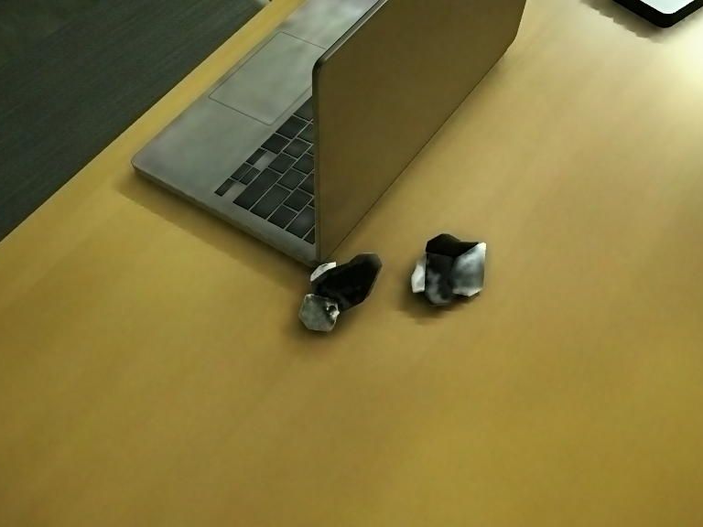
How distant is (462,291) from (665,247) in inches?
6.41

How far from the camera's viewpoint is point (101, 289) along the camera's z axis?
625 millimetres

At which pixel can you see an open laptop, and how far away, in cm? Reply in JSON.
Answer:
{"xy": [299, 167], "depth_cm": 66.0}

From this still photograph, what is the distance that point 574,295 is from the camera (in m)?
0.576

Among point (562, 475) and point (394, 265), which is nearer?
point (562, 475)

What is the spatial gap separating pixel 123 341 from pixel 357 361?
0.183m

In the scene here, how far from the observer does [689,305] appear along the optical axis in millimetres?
562

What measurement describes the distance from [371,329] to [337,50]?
228mm

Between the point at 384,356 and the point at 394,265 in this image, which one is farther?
the point at 394,265

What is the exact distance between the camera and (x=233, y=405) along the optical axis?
1.810 feet

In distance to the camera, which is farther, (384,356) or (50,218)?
(50,218)

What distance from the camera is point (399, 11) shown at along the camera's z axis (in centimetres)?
46.6

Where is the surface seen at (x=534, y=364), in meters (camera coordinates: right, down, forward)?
(0.130, 0.072, 0.547)

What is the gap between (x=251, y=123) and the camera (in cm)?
69.9

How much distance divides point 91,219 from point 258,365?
219mm

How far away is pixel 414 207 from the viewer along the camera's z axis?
0.642 m

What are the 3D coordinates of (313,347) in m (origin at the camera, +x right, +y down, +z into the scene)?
(-0.028, 0.062, 0.573)

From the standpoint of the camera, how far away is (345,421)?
536 mm
